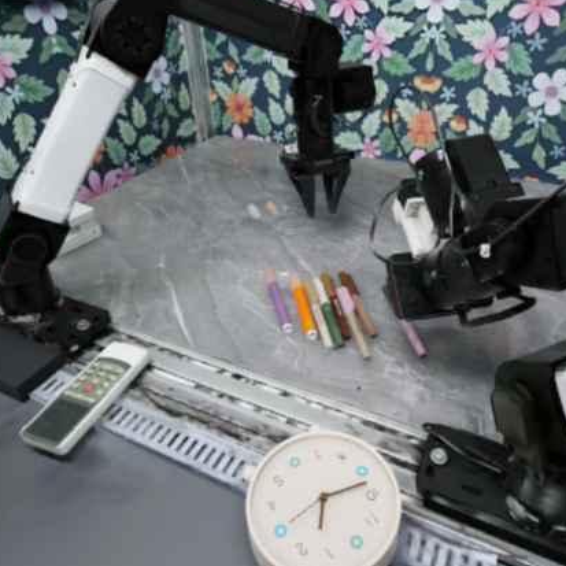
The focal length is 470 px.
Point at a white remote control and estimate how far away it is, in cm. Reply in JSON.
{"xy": [104, 384], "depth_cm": 50.4}
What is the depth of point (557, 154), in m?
0.996
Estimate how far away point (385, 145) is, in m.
1.146
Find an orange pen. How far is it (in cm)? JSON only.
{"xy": [311, 326], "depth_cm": 59.4}
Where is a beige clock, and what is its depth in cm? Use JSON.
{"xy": [344, 509], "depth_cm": 37.4}
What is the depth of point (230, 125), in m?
1.309
